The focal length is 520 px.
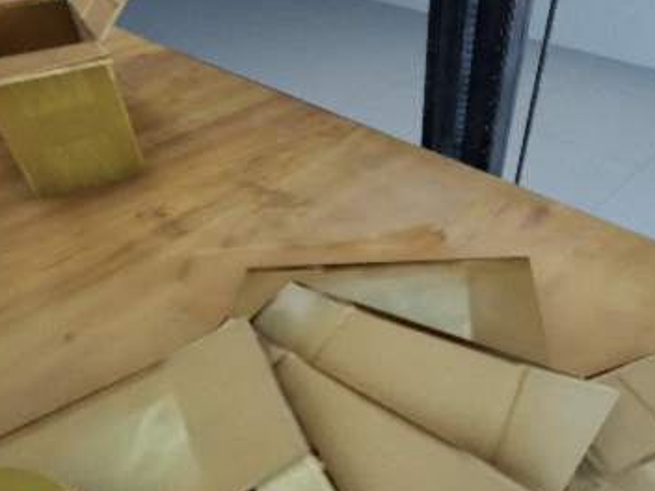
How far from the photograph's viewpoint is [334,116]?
510 millimetres

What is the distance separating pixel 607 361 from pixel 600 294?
0.053 m

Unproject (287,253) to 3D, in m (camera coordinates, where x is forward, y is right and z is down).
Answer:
(0.348, -0.025, 0.009)

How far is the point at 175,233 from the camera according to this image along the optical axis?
0.375 meters

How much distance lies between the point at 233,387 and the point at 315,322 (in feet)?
0.176

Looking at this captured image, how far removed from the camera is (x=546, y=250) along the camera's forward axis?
0.332 metres

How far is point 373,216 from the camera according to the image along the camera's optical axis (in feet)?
1.232

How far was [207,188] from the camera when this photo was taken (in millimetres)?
420

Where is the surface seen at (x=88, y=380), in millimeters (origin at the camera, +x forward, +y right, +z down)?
(275, -123, 73)

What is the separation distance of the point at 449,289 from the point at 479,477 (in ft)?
0.376

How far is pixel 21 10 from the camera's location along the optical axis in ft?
1.576

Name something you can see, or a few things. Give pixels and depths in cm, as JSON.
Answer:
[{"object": "brown cardboard box", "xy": [82, 110], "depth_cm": 40.5}]

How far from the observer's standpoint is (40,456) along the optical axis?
8.48 inches

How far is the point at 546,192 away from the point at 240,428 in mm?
1812

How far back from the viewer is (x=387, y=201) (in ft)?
1.277
